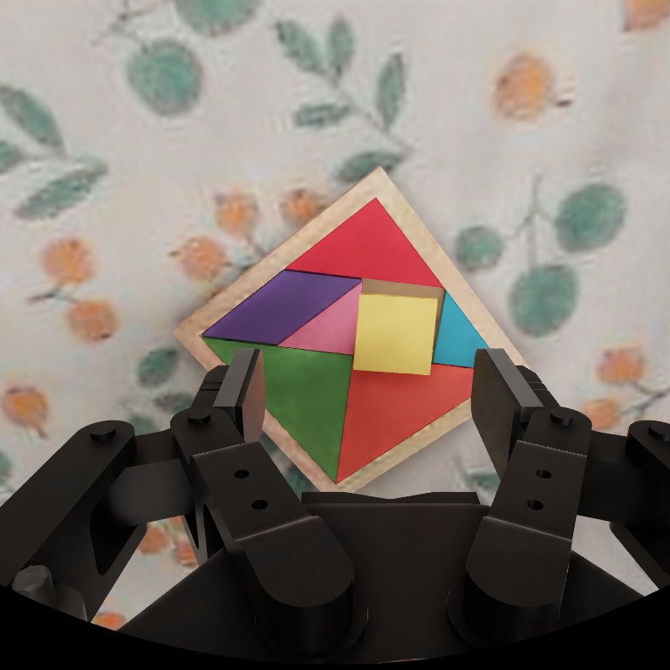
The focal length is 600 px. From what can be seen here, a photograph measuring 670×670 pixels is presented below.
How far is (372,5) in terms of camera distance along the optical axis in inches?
9.16

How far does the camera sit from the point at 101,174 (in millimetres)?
259

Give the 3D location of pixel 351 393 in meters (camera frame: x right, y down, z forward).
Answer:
(0.008, 0.027, 0.285)

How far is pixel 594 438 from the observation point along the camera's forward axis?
0.13 meters

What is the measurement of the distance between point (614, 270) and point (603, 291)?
1.0cm

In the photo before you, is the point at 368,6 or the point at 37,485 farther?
the point at 368,6

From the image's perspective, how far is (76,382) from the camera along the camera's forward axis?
29.6cm

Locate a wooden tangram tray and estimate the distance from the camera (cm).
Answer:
(209, 311), 27.2 cm

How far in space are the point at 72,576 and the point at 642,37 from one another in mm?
262

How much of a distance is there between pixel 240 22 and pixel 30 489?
0.657 feet

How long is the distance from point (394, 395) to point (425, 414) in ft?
0.06

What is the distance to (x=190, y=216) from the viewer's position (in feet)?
0.87

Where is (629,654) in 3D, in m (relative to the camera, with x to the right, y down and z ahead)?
(0.008, 0.008, 0.016)

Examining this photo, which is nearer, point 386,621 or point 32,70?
point 386,621

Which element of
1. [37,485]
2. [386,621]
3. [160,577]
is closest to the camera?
[386,621]

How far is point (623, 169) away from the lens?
0.25 meters

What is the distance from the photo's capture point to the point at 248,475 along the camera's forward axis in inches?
3.91

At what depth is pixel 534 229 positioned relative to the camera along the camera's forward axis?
262 millimetres
